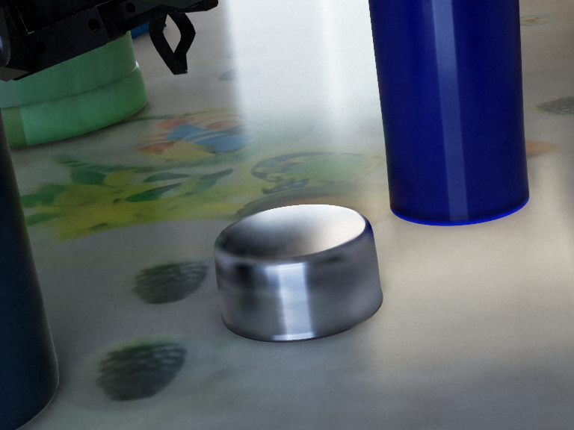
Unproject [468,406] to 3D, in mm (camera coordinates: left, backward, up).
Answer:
(-63, -393, -67)

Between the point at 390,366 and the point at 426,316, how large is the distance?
4.2 cm

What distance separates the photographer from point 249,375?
43.5cm

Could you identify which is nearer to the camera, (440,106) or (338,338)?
(338,338)

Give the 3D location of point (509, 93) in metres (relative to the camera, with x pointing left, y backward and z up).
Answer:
(-0.106, -0.538, 0.058)

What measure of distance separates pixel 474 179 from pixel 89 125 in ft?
1.15

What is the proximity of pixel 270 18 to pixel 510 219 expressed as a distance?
63.2cm

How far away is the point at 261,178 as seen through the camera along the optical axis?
65.8cm

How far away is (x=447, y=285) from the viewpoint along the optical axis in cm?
48.8

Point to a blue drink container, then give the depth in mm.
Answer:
(432, 118), 535 mm

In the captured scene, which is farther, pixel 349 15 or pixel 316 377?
pixel 349 15

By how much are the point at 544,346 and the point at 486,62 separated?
15.6cm

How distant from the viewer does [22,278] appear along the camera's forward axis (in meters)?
0.41

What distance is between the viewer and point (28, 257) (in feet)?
1.38

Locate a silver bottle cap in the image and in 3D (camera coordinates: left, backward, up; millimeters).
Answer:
(285, 284), at (0, -448, -27)

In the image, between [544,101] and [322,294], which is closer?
[322,294]

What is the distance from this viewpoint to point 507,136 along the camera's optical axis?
1.786ft

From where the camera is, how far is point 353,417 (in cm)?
39.6

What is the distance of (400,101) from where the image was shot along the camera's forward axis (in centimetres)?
54.2
